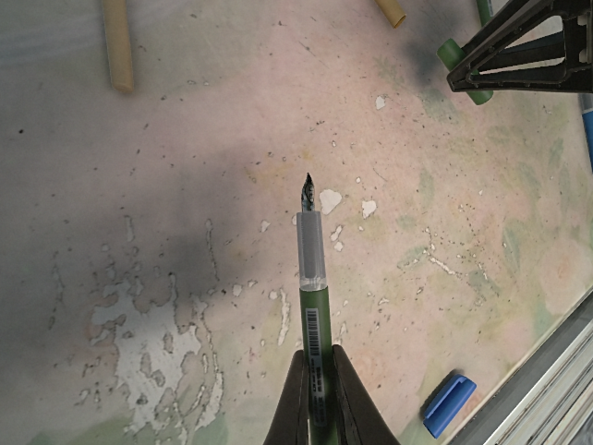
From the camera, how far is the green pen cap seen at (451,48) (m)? 0.134
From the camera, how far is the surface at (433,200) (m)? 0.183
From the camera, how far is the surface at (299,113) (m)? 0.164
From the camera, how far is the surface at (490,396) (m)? 0.197
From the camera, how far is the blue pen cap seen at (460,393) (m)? 0.175
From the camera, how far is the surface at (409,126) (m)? 0.179
